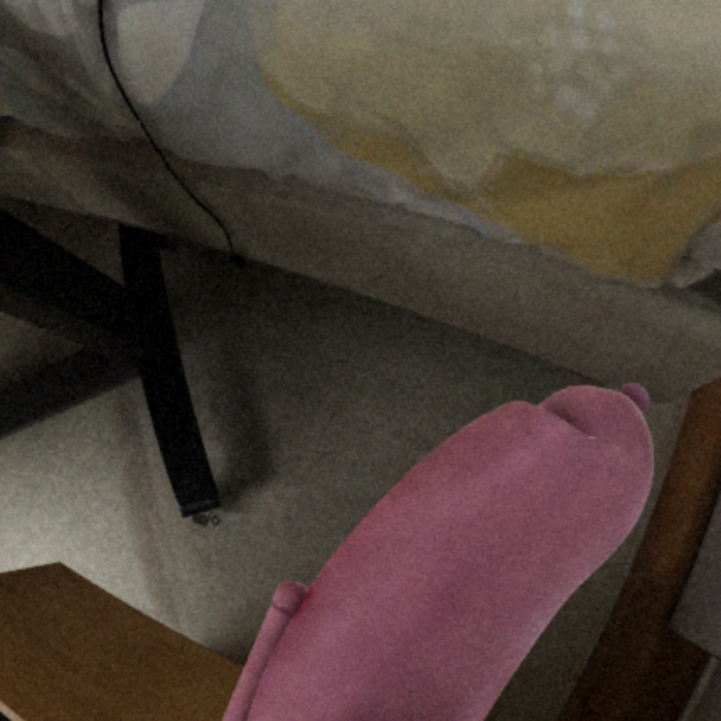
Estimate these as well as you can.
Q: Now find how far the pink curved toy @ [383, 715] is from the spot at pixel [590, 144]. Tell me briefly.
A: Straight line: 378 millimetres.
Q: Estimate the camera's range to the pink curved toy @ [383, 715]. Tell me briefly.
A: The camera is 90 millimetres from the pink curved toy @ [383, 715].
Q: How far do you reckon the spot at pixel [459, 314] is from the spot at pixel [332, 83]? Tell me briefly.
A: I'd say 377 millimetres.
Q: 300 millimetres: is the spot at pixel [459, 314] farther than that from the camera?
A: Yep
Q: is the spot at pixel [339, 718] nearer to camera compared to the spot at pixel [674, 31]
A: Yep
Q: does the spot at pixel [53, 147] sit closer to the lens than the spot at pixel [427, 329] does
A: Yep
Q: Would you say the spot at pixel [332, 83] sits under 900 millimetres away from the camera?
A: Yep
